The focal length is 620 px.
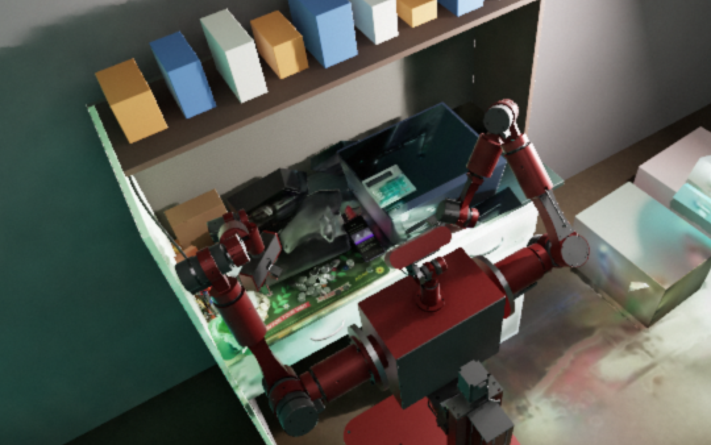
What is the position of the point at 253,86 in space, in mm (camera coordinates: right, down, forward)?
(-272, -363, 1655)

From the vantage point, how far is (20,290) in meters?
2.112

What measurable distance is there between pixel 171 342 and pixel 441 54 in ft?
5.378

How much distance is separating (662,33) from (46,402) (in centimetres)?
322.5

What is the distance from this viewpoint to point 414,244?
1357 mm

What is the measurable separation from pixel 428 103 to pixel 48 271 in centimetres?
149.7

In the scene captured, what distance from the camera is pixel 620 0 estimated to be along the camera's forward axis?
2.663m

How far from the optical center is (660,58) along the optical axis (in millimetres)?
3109

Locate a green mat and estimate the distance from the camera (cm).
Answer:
(285, 296), 200.3 cm

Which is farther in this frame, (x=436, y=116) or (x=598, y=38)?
(x=598, y=38)

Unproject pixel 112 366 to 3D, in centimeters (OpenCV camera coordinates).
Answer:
(-101.1, 60.0, 259.7)

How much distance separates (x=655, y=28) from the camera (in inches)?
114.88

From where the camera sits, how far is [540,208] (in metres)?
1.557

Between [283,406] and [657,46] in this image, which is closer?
[283,406]

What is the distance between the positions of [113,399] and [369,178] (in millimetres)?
1609

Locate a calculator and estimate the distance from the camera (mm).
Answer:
(395, 181), 2022 mm

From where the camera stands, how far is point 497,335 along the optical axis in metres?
1.577

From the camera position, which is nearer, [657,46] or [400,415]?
[400,415]

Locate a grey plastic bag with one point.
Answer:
[316, 211]

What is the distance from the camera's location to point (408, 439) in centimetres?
227.9
